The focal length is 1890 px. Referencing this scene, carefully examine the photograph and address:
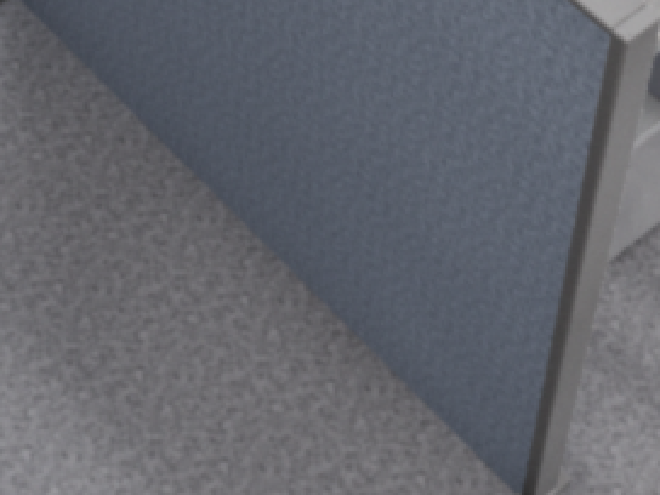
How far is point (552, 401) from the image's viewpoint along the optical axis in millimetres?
1947

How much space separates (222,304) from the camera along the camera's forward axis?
231.5 cm

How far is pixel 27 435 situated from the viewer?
2216 mm

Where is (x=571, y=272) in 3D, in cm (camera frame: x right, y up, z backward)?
(22.4, -2.4, -175.4)

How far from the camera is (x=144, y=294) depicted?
2322mm

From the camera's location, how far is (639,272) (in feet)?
7.685

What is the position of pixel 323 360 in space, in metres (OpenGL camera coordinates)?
(-0.007, -0.134, -2.272)

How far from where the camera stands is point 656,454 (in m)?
2.202

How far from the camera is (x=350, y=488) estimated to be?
7.147 ft

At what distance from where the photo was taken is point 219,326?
2298 mm

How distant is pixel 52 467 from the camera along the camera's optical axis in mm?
2194
